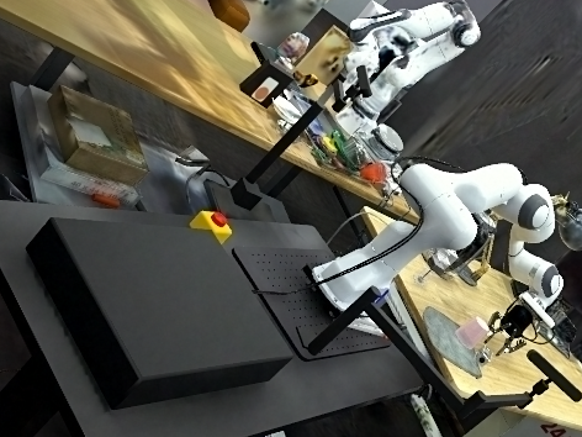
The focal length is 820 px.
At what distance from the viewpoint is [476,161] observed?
4.154 m

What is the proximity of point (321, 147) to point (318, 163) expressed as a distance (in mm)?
80

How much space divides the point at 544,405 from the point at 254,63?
1.686 meters

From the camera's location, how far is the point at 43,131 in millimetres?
2910

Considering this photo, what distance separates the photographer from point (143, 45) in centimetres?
263.5

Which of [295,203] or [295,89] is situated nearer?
[295,89]

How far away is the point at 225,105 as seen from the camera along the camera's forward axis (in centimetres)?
274.7

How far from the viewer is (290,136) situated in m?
2.301

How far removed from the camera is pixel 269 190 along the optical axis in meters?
4.025

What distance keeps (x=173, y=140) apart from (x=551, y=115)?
1.818 metres

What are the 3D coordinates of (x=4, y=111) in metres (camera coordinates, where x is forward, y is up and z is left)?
(3.095, 0.391, 1.045)

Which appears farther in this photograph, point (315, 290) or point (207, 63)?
point (207, 63)

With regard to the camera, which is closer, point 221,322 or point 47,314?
point 47,314

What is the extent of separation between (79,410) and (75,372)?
7.8 centimetres

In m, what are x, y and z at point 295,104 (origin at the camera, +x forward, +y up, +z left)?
(3.168, 0.440, -0.017)

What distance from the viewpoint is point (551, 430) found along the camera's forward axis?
10.674ft

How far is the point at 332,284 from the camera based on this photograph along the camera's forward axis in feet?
6.888
